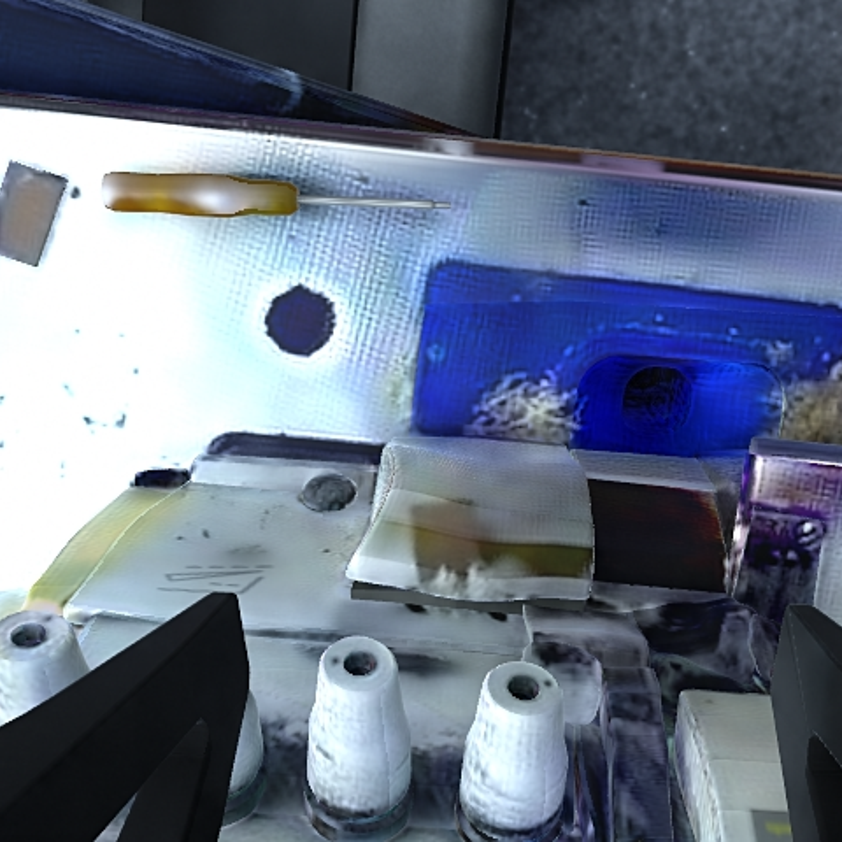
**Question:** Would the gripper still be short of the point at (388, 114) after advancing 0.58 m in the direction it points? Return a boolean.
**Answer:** False

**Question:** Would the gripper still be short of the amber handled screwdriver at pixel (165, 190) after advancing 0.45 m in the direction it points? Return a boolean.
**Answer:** False

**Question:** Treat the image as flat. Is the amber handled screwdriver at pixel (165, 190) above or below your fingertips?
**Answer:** Above.

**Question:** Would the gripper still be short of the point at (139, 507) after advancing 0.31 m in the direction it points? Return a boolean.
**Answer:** False

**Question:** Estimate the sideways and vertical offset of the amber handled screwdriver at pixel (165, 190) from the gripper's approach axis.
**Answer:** Left by 0.134 m; down by 0.024 m.

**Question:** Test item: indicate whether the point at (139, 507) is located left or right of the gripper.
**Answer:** Left.

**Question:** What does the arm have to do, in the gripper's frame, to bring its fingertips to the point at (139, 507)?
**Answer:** Left by 0.147 m; down by 0.134 m; forward by 0.216 m.

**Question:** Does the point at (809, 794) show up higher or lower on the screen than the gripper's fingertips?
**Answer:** Lower.

